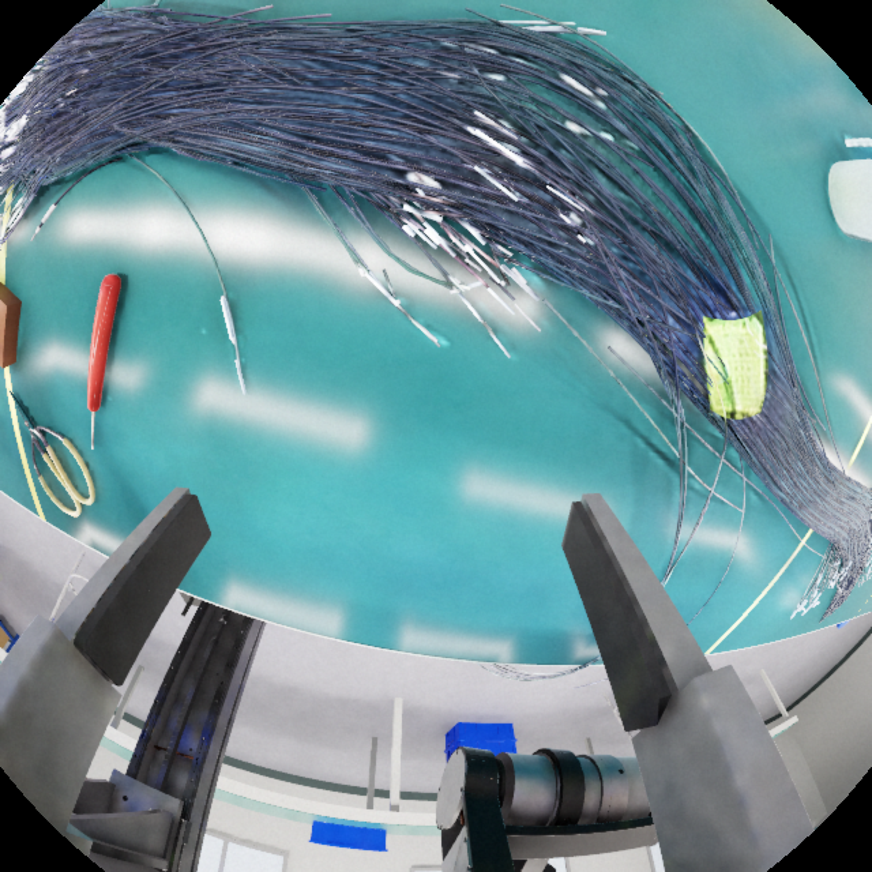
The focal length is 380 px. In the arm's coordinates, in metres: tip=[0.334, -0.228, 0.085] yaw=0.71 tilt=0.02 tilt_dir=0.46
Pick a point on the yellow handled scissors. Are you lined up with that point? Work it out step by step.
Yellow handled scissors: pixel (74, 493)
Where the gripper would land: (402, 375)
Gap right in the image ≈ -0.264 m
Gap up in the image ≈ -0.075 m
Image right, in the arm's axes = (cos(yaw), sin(yaw)) = (cos(0.71), sin(0.71)) = (0.758, 0.652)
Image up, in the arm's axes = (-sin(yaw), cos(yaw)) = (-0.652, 0.758)
Move = gap right * image right + gap up * image up = -0.264 * (0.758, 0.652) + (-0.075) * (-0.652, 0.758) = (-0.151, -0.229) m
New position = tip + move = (0.334, -0.228) + (-0.151, -0.229) = (0.183, -0.457) m
Distance to move = sqrt((-0.151)^2 + (-0.229)^2) = 0.274 m
Lined up (within 0.02 m)? 0.274 >= 0.02, so no
